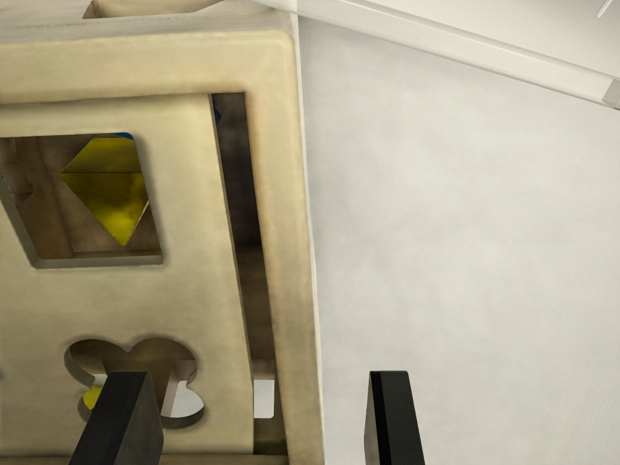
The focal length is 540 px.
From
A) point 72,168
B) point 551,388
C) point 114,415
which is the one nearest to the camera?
point 114,415

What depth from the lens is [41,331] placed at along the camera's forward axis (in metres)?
0.145

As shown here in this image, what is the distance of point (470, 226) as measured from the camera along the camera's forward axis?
0.915 feet

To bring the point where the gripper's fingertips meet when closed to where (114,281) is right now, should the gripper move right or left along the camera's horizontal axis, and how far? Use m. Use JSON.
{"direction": "left", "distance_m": 0.040}

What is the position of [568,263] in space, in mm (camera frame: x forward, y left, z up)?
(291, -140, -17)

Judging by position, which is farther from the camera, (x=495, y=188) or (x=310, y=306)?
(x=495, y=188)

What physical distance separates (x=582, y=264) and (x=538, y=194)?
5.4 centimetres

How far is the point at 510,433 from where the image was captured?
362 millimetres

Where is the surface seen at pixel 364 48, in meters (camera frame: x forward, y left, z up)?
(0.233, -0.023, 0.080)

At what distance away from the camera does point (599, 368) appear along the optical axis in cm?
33.1

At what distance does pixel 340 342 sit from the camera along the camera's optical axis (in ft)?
1.051

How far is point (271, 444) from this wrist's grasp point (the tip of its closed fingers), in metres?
0.078

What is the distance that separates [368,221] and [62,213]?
0.154 meters

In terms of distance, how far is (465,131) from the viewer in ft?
0.828

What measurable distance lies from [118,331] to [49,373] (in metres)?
0.027

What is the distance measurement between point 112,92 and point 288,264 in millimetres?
49

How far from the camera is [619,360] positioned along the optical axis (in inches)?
12.87

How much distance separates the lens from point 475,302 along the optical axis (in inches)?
11.98

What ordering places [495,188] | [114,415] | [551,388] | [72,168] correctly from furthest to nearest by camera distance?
[551,388], [495,188], [72,168], [114,415]

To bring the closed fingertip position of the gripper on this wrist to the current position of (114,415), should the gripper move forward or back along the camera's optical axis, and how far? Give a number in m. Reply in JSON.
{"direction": "back", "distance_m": 0.018}

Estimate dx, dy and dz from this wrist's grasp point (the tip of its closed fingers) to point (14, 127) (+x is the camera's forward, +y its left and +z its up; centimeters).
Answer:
(0.8, 5.4, 5.6)

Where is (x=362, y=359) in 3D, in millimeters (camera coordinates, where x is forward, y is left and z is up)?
(327, -32, -77)

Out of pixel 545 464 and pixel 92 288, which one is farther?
pixel 545 464

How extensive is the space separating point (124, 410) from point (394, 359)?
0.254 m

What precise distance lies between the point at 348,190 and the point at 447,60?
0.248ft

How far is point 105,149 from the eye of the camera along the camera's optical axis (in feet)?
0.766

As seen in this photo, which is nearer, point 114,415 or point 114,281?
point 114,415
